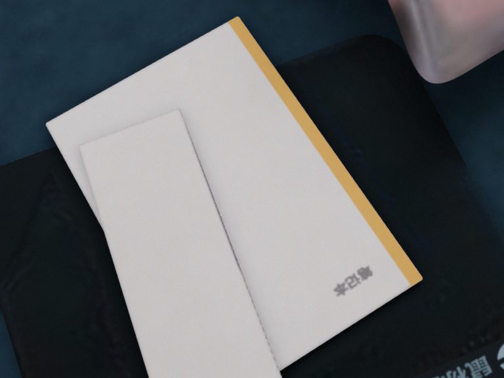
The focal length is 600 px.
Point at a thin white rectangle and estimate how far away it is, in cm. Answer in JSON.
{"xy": [159, 161], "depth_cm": 37.2}
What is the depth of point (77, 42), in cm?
41.4
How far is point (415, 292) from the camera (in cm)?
35.7
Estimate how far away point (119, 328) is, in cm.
35.5
